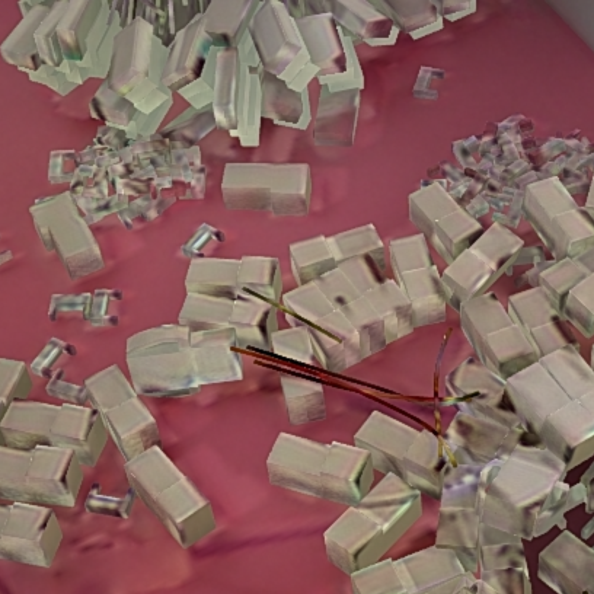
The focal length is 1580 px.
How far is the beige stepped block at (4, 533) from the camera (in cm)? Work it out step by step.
True span ≈ 1.4 cm
Edges: (0, 559), (10, 505)
Span in pixels = sqrt((10 - 0)^2 + (559 - 505)^2) = 55 px
Depth = focal length * true span / span in pixels = 1580 * 1.4 / 55 = 40.2 cm
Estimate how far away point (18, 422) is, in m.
0.400
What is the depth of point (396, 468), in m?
0.389
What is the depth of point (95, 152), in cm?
46.4
